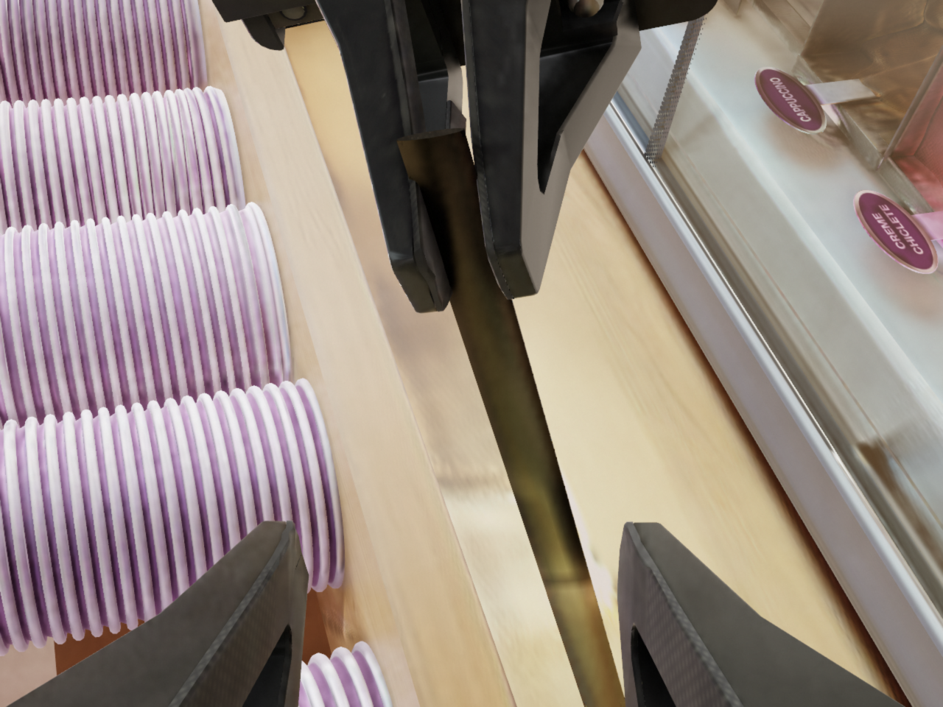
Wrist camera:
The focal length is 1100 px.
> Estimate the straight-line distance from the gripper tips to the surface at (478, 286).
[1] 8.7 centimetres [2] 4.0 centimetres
[2] 4.0 centimetres
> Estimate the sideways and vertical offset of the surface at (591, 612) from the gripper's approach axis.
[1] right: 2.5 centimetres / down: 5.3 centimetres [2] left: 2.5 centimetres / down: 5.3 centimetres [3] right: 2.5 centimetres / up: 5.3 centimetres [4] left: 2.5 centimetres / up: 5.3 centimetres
[1] right: 2.5 centimetres / down: 5.3 centimetres
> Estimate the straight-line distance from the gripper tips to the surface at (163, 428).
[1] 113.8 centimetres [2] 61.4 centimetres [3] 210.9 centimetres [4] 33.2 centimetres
[4] 33.2 centimetres
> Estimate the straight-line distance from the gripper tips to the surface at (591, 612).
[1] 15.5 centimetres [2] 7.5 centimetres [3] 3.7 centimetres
[2] 7.5 centimetres
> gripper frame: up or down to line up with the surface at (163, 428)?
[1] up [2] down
[2] down
